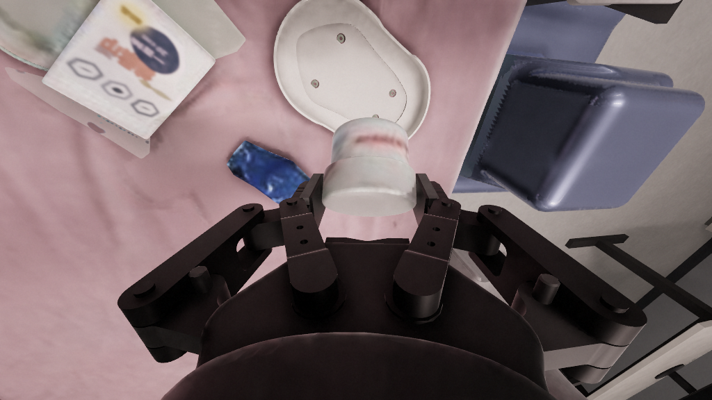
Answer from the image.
For this image, determine the depth of the blue packet at (282, 171). [inches]
Roughly 10.8 in
For this image, determine the depth of the spot at (21, 5). [inches]
Roughly 6.9 in
For this image, determine the depth of the white box at (127, 86). [inches]
Roughly 8.1 in
